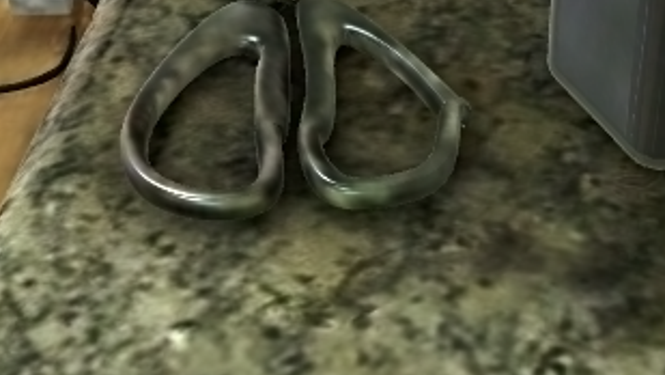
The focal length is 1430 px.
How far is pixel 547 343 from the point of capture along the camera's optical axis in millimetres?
320

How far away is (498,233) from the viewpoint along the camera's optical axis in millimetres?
347

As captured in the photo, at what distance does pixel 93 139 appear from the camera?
38.1cm

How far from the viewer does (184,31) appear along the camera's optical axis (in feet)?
1.366

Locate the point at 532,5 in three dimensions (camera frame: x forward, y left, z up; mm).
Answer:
(417, -58, 53)

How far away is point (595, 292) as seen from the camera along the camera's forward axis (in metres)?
0.331

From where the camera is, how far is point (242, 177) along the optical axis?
36.7 cm

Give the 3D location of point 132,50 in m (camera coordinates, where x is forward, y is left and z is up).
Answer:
(0.410, 0.058, 0.039)

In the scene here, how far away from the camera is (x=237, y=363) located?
32.0 cm

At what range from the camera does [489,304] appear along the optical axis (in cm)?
33.0

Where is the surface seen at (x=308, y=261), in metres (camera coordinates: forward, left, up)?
(0.343, 0.006, -0.018)

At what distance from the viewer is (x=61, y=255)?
1.144ft
